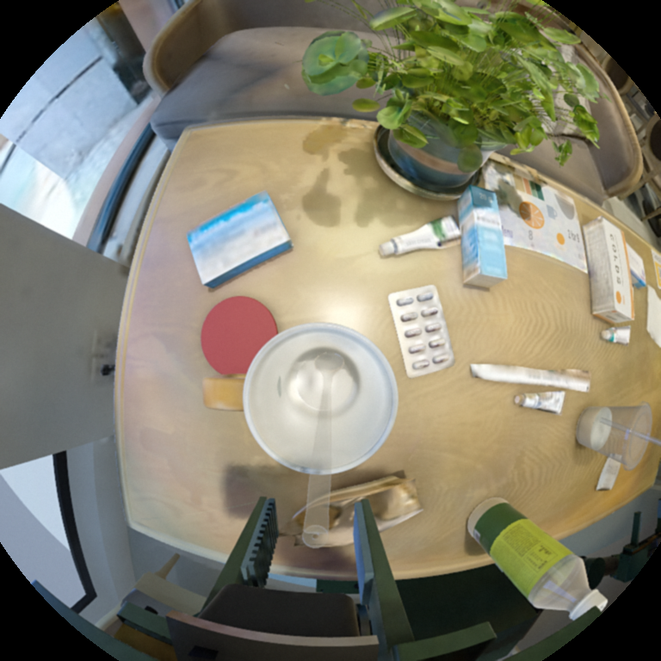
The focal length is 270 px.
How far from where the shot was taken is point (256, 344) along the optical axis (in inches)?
10.70

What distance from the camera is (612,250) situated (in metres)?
0.240

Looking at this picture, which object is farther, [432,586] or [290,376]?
[432,586]

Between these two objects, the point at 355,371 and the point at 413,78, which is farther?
the point at 355,371

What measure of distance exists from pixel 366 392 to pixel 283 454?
0.101 meters

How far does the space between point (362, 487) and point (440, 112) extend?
14.84 inches

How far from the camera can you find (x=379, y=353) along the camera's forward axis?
0.488 feet

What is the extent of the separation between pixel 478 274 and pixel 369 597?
27.7 centimetres

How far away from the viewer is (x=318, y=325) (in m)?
0.151

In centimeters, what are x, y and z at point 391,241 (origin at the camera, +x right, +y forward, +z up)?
(6.5, 27.5, 9.6)

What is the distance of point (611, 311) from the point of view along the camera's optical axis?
24.2 centimetres

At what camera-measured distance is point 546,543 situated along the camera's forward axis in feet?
0.452

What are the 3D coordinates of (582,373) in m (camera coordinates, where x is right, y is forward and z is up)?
(0.369, 0.271, -0.062)

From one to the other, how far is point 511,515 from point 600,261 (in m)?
0.387

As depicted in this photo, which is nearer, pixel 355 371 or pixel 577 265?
pixel 355 371

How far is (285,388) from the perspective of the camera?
0.246 metres

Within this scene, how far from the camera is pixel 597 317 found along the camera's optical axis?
28.0 centimetres
